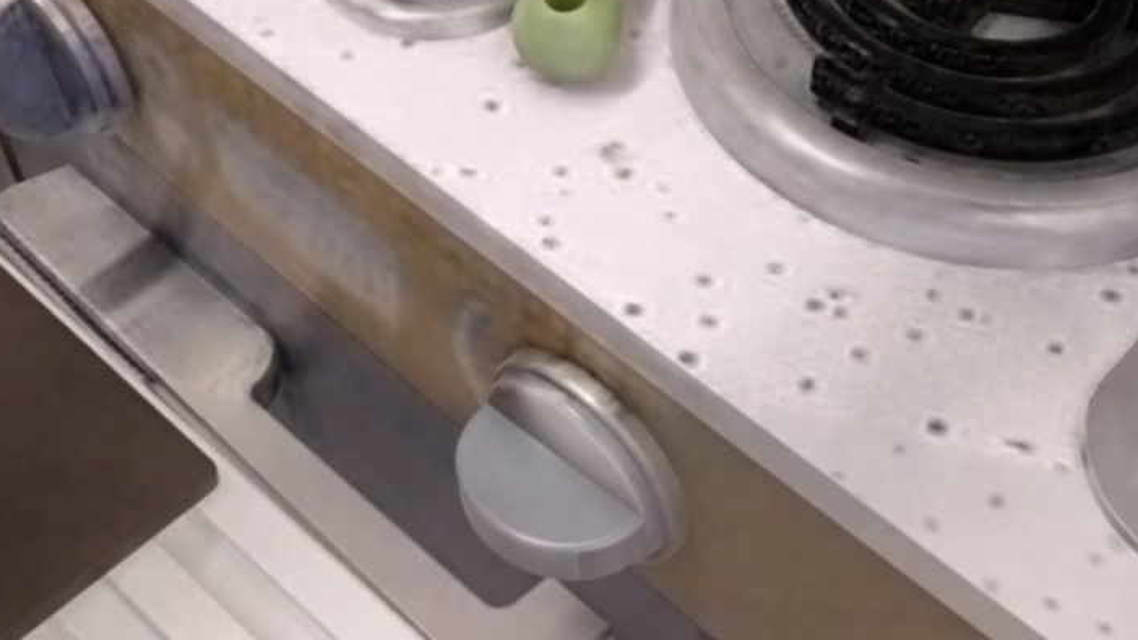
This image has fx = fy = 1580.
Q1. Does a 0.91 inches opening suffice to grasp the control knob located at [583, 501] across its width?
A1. no

